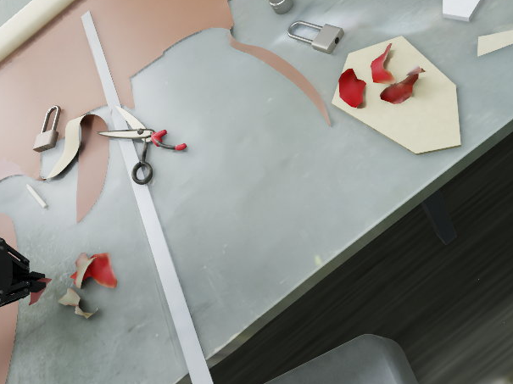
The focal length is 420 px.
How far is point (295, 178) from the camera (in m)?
0.612
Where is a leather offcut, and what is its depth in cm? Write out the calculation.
Location: (105, 273)
Edge pixels: (99, 283), (107, 252)
Apparent size = √((107 − 99)² + (283 − 252)²) = 32 px
Real size ≈ 4.9 cm
Depth = focal length × real size / apparent size = 420 × 4.9 / 32 = 64.3 cm
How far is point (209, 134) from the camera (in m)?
0.716
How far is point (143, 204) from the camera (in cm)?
69.5
